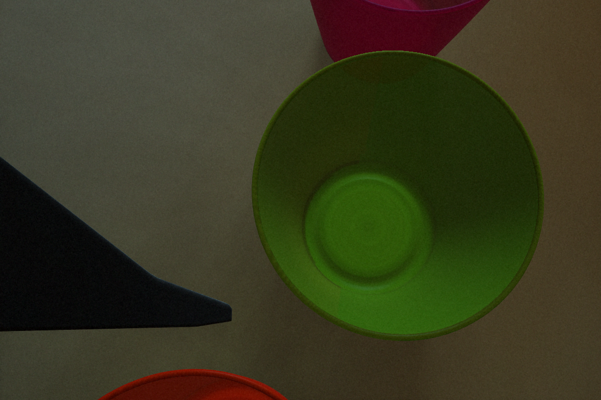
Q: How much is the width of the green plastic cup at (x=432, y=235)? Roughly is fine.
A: Around 8 cm.
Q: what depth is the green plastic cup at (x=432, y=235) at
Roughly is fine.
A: Around 23 cm.
